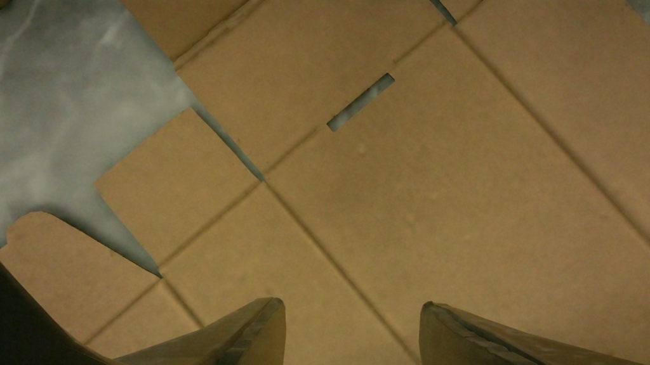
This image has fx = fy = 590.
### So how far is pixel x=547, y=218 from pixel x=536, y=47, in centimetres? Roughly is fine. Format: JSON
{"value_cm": 6}

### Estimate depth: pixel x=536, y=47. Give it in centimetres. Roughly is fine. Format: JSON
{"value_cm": 22}

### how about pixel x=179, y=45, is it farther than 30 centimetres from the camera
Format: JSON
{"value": false}

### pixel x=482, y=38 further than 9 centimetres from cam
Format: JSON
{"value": true}

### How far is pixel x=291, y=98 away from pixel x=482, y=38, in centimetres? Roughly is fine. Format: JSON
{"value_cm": 7}

